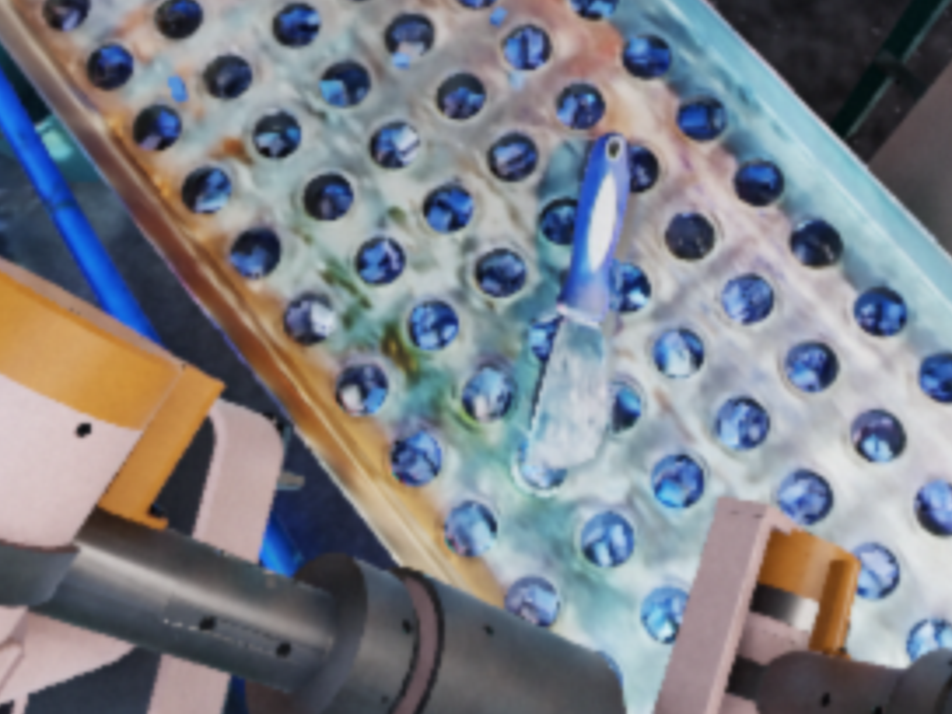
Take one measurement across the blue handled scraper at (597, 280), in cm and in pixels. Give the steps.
True span ~ 21.2 cm
Opposite edges: (558, 468), (627, 140)
Apparent span = sqrt((627 - 558)**2 + (468 - 140)**2) = 335 px
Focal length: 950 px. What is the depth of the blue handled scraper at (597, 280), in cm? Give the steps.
Depth = focal length * true span / apparent span = 950 * 21.2 / 335 = 60.1 cm
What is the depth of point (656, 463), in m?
0.58
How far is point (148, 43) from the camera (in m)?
0.65
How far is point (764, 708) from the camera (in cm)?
38.0
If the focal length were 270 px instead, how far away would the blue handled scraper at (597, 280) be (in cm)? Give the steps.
Depth = focal length * true span / apparent span = 270 * 21.2 / 335 = 17.1 cm
